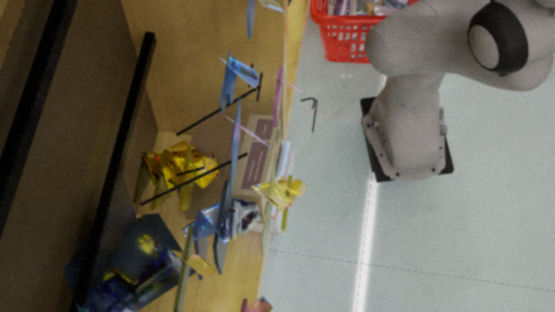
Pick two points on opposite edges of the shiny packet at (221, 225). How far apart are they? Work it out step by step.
Physical size ~ 7.3 cm
Edges: (201, 210), (237, 237)
Size in the image = sqrt((237 - 201)**2 + (237 - 210)**2) = 45 px
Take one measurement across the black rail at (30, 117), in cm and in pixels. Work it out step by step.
Physical size ~ 3.0 cm
Edges: (15, 112), (39, 120)
Size in the image = sqrt((39 - 15)**2 + (120 - 112)**2) = 25 px
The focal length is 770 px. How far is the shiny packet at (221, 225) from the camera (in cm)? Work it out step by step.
Depth = focal length * physical size / size in the image = 770 * 7.3 / 45 = 124.9 cm
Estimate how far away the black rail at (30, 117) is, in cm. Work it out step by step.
Depth = focal length * physical size / size in the image = 770 * 3.0 / 25 = 92.4 cm
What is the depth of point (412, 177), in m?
1.655
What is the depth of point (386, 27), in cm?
136.2
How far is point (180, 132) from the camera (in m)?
1.290
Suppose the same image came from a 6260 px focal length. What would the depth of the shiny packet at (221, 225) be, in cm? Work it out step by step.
Depth = focal length * physical size / size in the image = 6260 * 7.3 / 45 = 1015.5 cm
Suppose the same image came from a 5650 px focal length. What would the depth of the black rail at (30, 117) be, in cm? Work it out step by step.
Depth = focal length * physical size / size in the image = 5650 * 3.0 / 25 = 678.0 cm
